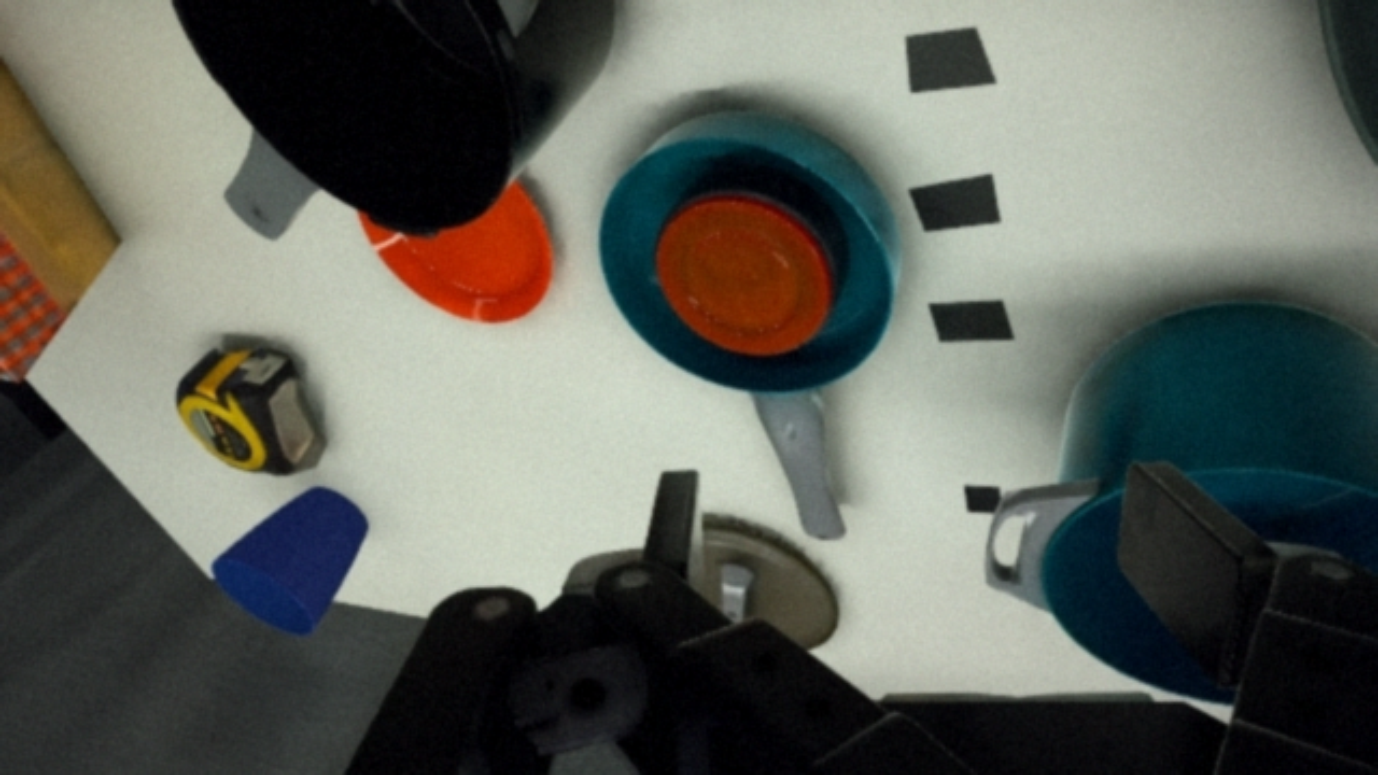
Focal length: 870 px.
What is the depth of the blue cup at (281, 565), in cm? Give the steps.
Actual size ~ 10.0 cm
Opposite edges: (252, 614), (330, 488)
Apparent size = sqrt((330 - 252)**2 + (614 - 488)**2) = 148 px
Distance from the camera = focal length * actual size / apparent size = 870 * 10.0 / 148 = 58.8 cm
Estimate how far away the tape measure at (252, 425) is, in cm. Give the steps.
Actual size ~ 8.0 cm
Opposite edges: (222, 350), (272, 475)
Apparent size = sqrt((272 - 222)**2 + (475 - 350)**2) = 135 px
Distance from the camera = focal length * actual size / apparent size = 870 * 8.0 / 135 = 51.6 cm
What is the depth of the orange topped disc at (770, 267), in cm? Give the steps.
Actual size ~ 7.0 cm
Opposite edges: (666, 215), (838, 301)
Apparent size = sqrt((838 - 666)**2 + (301 - 215)**2) = 192 px
Distance from the camera = focal length * actual size / apparent size = 870 * 7.0 / 192 = 31.7 cm
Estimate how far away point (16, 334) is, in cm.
44.0
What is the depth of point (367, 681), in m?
1.17
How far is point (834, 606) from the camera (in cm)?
46.6
